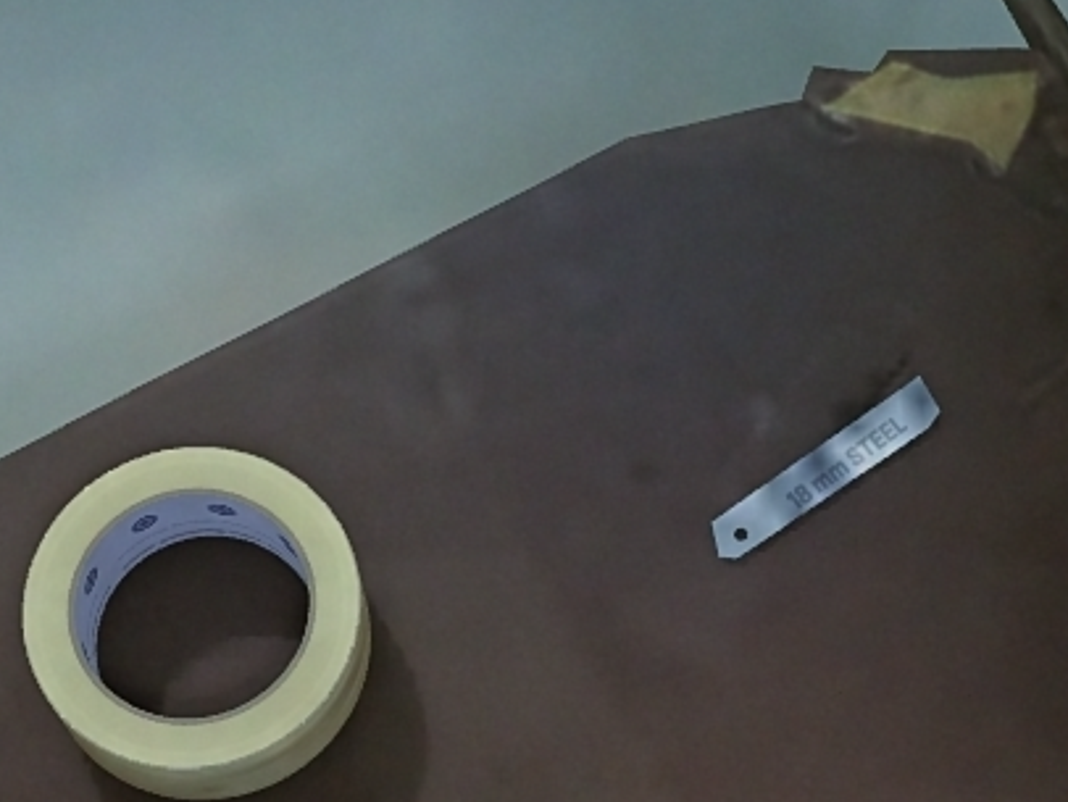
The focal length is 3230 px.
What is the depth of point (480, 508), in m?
1.122
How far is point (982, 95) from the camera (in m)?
1.188
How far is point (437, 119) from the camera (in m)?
1.968
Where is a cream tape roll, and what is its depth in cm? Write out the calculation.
Position in the image: (127, 521)
Edge pixels: (119, 465), (277, 780)
Size in the image = √((277 - 119)² + (780 - 465)²) = 352 px
Physical size ≈ 11.6 cm
Depth = focal length · physical size / size in the image = 3230 · 11.6 / 352 = 106.4 cm
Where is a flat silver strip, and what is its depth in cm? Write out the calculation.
Position in the image: (751, 514)
Edge pixels: (718, 546), (930, 397)
Size in the image = √((930 - 718)² + (546 - 397)²) = 259 px
Physical size ≈ 9.3 cm
Depth = focal length · physical size / size in the image = 3230 · 9.3 / 259 = 116.0 cm
